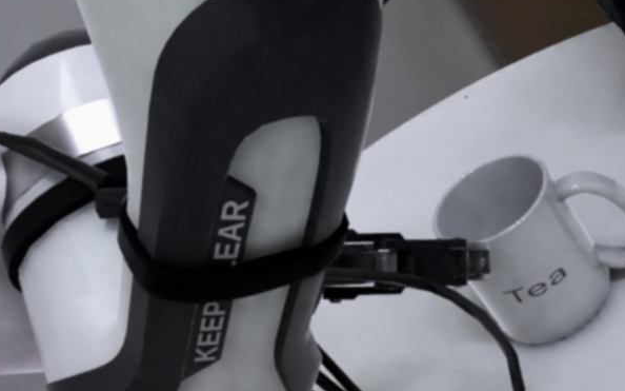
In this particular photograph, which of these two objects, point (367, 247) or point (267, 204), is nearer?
point (267, 204)

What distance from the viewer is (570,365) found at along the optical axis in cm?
74.6

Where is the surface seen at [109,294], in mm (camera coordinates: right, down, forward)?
(-69, 34, 417)

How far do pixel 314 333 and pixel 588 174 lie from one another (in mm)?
279

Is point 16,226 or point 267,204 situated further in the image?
point 16,226

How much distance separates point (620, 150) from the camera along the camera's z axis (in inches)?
34.42

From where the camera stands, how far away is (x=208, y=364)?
38.6 centimetres

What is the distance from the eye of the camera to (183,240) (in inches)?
12.99

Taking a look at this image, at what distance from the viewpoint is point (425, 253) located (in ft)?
2.028

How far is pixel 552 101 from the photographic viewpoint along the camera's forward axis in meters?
0.970

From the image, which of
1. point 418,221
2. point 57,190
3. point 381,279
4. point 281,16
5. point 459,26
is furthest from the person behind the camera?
point 459,26

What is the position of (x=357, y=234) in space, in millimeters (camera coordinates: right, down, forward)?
(24, 21, 649)

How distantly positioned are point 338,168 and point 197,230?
4.2 centimetres

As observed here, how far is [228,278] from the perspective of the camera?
0.342 metres

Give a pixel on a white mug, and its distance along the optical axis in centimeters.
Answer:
[495, 194], 79.5 centimeters

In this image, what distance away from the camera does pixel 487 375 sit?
78.2 cm

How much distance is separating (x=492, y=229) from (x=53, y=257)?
1.407ft

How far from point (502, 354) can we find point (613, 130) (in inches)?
8.41
